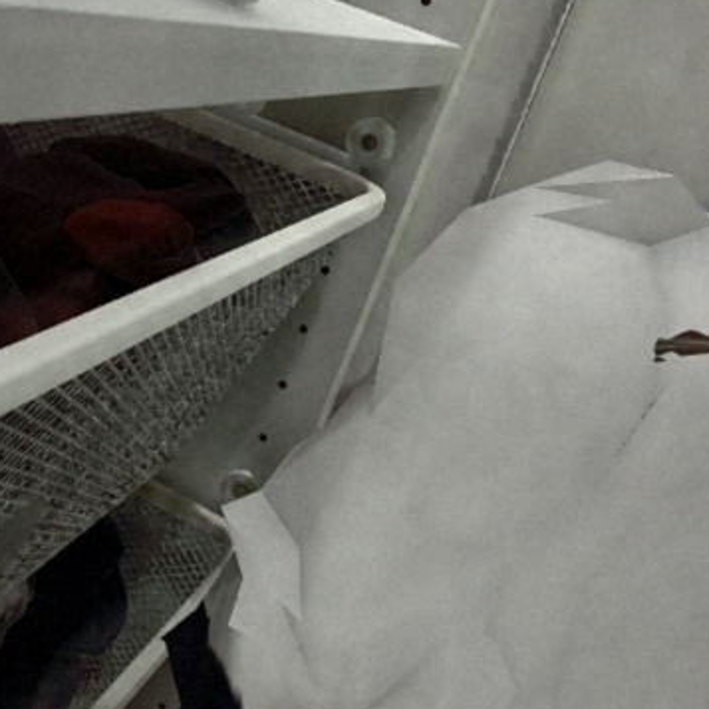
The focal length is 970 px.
Question: In this picture, how far from the camera is the surface at (422, 271)?
Answer: 29.2 cm

Question: Report the depth value at the surface at (223, 533).
Answer: 48.8 cm

Question: Of the surface at (358, 288) and the surface at (298, 549), which sits deeper in the scene?
Answer: the surface at (358, 288)

